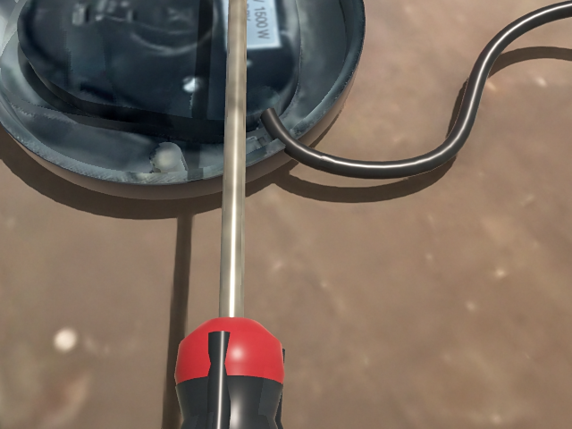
Would you say the red handled screwdriver at (x=228, y=385) sits under 17 cm away from the camera?
1) Yes
2) No
1
How far into the scene is the spot at pixel (x=110, y=0), counting from the camera?
1) 12.8 cm
2) 24.1 cm
2
Depth to the black power cord at (x=362, y=166), please.
1) 41.6 cm
2) 29.4 cm
3) 20.8 cm
3
Checking: how far is the spot at pixel (x=189, y=76) from my camera right now?
1) 22.3 cm
2) 47.7 cm
1
Depth ordering question: the spot at pixel (x=455, y=139) in front of the spot at pixel (x=258, y=392) relative to the camera?
1) No
2) Yes
1
quick q: the spot at pixel (x=127, y=118) under 51 cm from the cam?
1) Yes
2) No
1
